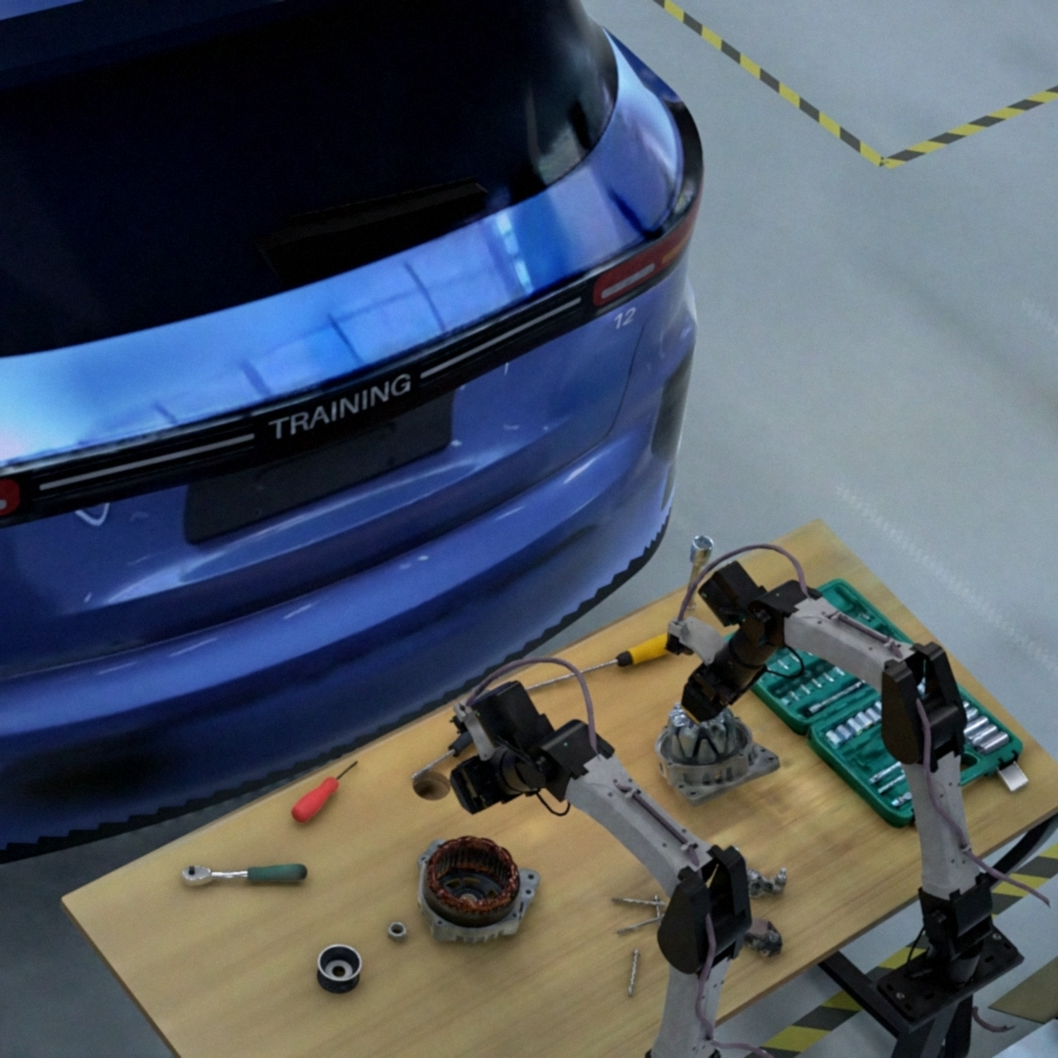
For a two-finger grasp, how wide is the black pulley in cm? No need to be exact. 5 centimeters
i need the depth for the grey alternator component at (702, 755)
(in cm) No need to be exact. 352 centimeters
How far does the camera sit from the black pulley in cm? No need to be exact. 329 centimeters
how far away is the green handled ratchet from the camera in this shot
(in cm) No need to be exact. 337 centimeters
